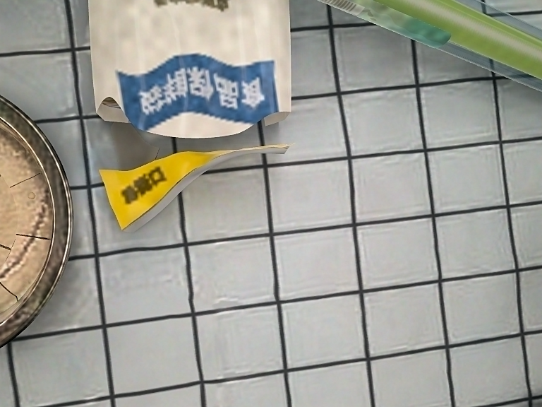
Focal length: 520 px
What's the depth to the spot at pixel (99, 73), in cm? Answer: About 24.2 centimeters.
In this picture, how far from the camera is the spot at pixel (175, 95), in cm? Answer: About 24.6 centimeters.
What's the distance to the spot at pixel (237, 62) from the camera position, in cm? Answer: About 24.3 centimeters.
